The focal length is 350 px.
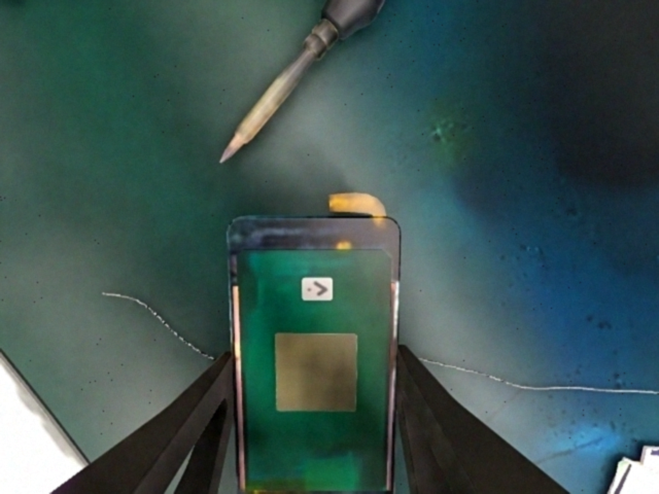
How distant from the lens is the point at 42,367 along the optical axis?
6.78 inches

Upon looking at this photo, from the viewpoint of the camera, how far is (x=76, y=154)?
160 millimetres

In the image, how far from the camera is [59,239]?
165 mm

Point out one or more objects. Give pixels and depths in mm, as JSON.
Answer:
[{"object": "soldering iron", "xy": [315, 47], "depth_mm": 140}]

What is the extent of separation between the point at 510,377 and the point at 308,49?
7.03 inches

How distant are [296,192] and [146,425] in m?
0.109

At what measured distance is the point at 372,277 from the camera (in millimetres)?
111

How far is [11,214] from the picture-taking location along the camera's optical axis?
163 mm

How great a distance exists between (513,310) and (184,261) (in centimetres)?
16.0

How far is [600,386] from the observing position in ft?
0.574

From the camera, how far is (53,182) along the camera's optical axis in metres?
0.161

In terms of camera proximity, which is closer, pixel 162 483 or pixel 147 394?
pixel 162 483

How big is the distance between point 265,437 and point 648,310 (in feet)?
0.618

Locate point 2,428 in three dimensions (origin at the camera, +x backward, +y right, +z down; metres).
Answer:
(-0.173, -0.163, 0.090)

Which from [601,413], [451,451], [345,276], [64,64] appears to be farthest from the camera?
[601,413]

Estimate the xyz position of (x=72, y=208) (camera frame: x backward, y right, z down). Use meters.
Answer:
(-0.163, -0.120, -0.018)

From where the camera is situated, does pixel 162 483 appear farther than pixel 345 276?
No

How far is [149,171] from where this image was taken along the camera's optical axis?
16.1 centimetres
